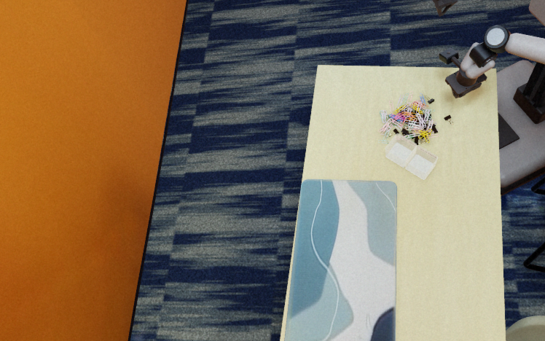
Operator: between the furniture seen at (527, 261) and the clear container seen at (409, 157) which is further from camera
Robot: the furniture
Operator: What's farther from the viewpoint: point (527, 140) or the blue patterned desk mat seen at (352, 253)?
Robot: point (527, 140)
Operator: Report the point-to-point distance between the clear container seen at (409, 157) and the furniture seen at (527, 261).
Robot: approximately 0.88 m
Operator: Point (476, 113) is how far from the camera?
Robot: approximately 1.70 m
